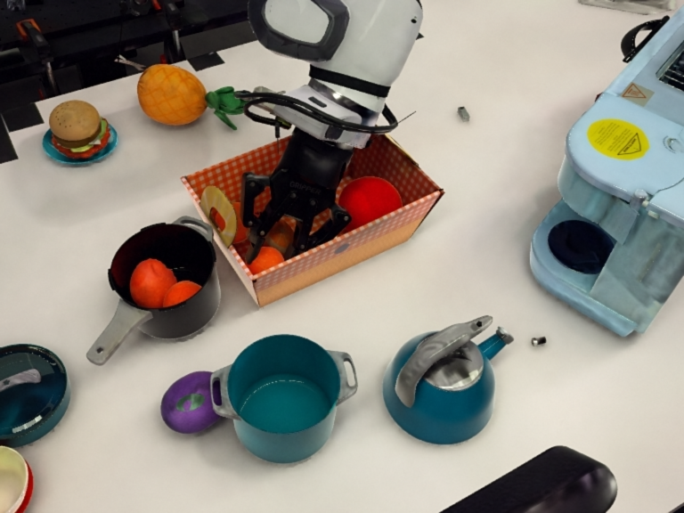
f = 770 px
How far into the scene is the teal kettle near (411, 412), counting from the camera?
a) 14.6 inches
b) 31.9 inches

b)

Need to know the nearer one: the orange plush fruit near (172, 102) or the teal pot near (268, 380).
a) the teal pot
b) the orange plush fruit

a)

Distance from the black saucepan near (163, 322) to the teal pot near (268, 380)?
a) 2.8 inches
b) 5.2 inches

b)

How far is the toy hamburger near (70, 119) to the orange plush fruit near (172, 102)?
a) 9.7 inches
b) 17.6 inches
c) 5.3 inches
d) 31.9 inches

c)

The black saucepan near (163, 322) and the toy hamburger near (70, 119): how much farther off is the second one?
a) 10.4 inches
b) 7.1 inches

b)

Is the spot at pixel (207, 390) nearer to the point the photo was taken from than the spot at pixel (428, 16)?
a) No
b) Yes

b)

